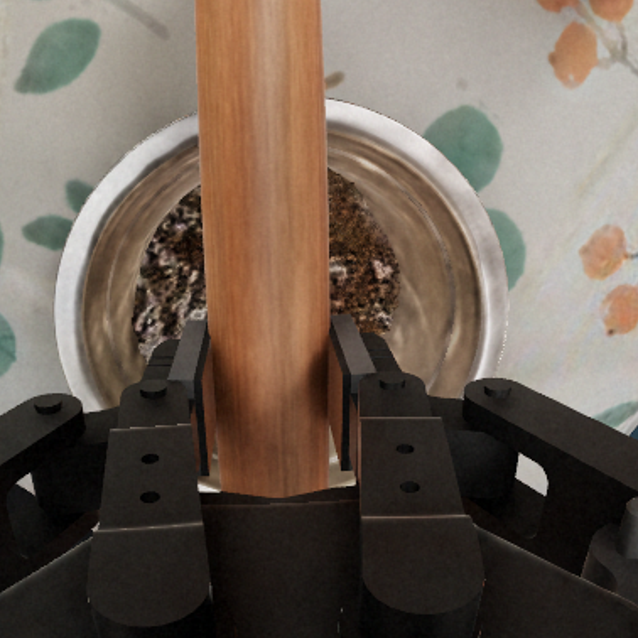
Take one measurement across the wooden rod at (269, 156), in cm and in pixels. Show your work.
Actual size ≈ 2.6 cm
Opposite edges: (199, 159), (327, 155)
Size in pixels = √((327 − 199)² + (159 − 155)²) = 128 px
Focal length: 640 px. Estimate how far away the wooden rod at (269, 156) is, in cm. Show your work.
Distance = focal length × actual size / size in pixels = 640 × 2.6 / 128 = 13.0 cm
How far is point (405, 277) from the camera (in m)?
0.22
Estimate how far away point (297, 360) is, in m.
0.14
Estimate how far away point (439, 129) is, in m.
0.21
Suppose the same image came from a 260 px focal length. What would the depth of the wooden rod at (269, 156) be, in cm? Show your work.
Distance = focal length × actual size / size in pixels = 260 × 2.6 / 128 = 5.3 cm
